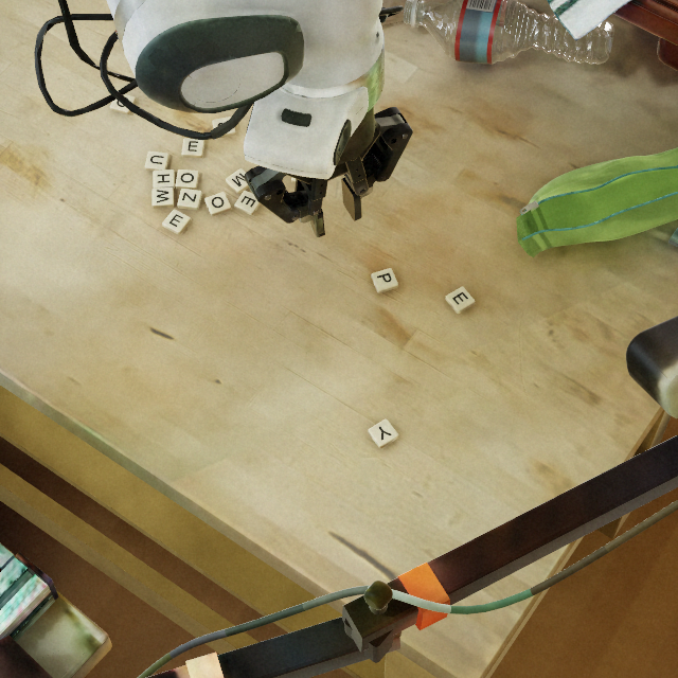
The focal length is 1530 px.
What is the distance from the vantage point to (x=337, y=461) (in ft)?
4.034

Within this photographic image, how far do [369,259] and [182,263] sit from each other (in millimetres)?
162

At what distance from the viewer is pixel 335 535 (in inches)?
47.18

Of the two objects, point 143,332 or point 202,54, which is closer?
point 202,54

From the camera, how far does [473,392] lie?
1259mm

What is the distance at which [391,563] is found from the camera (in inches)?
46.73

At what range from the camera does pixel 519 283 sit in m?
1.310

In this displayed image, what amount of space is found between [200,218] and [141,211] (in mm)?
53

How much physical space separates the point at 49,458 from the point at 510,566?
1.204 meters

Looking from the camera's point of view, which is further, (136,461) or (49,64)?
(49,64)

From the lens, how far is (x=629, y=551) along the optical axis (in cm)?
217.6

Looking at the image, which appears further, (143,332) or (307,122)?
(143,332)

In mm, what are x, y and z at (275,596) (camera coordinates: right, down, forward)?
(-74, 305, 1804)

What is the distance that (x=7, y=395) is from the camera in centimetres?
193.7

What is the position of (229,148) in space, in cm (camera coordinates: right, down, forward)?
(-9.9, -17.2, 138.2)

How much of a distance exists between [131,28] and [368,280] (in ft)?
1.307

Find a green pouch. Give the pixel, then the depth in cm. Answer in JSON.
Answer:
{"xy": [573, 195], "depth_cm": 135.3}

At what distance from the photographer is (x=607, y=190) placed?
4.450ft
